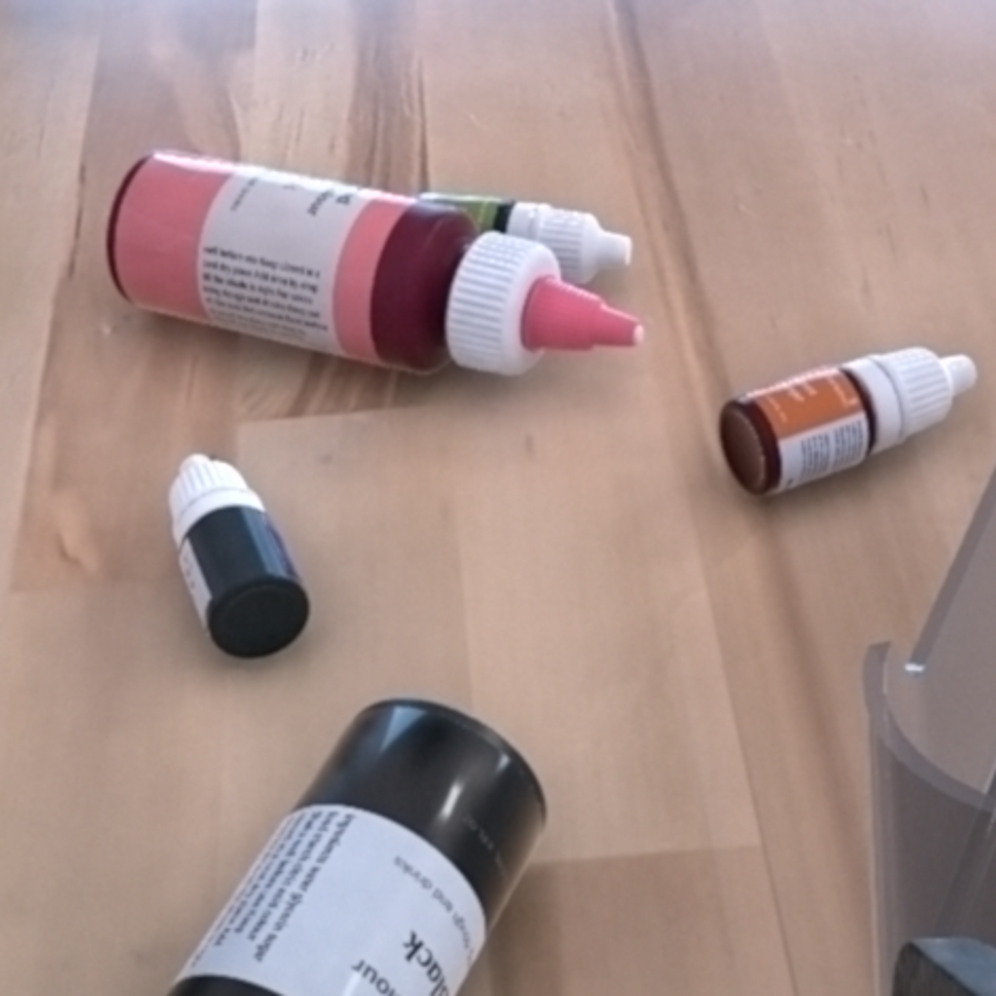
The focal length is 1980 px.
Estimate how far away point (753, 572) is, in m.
0.36
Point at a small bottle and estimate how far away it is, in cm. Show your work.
Location: (808, 445)
Opposite edges: (723, 456), (871, 403)
Size in the image = sqrt((871 - 723)^2 + (456 - 403)^2) = 157 px
Physical size ≈ 2.9 cm
Distance = focal length * physical size / size in the image = 1980 * 2.9 / 157 = 36.6 cm
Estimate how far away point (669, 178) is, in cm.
46.6
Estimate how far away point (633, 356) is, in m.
0.42
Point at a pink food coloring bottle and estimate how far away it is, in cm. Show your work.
Location: (199, 265)
Opposite edges: (268, 338), (305, 175)
Size in the image = sqrt((305 - 268)^2 + (338 - 175)^2) = 167 px
Physical size ≈ 3.5 cm
Distance = focal length * physical size / size in the image = 1980 * 3.5 / 167 = 41.5 cm
